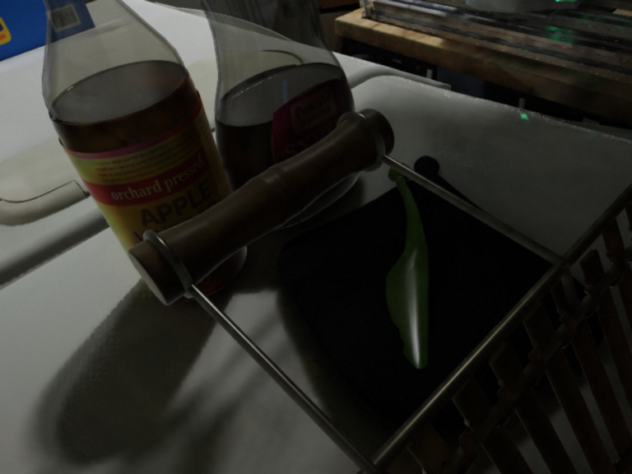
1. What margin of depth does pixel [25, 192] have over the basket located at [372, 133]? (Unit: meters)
0.207
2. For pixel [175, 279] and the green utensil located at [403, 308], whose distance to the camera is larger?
green utensil located at [403, 308]
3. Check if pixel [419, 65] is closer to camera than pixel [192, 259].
no
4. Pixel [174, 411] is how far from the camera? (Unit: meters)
0.223
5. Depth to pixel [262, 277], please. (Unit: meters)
0.281
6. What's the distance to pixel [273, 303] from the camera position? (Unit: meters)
0.264
